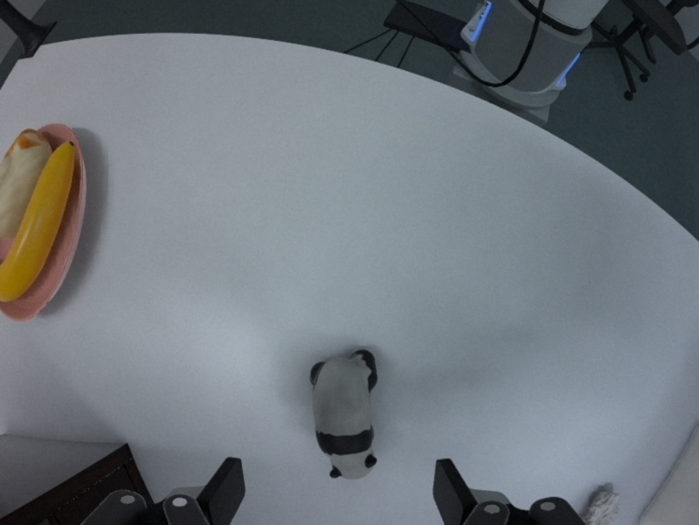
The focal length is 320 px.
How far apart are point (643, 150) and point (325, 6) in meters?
1.69

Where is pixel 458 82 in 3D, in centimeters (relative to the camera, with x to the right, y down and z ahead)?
(16.4, -27.0, 40.5)

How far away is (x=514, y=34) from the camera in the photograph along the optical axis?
0.28m

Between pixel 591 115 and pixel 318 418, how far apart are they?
63.93 inches

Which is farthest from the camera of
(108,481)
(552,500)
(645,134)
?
(645,134)

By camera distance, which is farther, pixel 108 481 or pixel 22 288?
pixel 22 288

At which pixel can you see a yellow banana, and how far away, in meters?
(25, 261), 0.172 meters

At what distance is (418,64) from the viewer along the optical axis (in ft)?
3.44

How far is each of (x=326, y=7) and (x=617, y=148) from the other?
1.48m

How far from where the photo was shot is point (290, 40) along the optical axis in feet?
3.47

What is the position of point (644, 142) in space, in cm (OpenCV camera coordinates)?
(152.9, -62.0, 104.6)

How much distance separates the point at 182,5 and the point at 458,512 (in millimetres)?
1960

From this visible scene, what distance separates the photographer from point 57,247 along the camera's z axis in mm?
206

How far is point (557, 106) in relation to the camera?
1.04 meters

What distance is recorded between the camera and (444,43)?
380mm

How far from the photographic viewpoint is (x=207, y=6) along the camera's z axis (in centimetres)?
109.1

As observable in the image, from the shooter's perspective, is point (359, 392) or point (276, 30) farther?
point (276, 30)

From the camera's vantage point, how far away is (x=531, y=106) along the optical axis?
0.37m
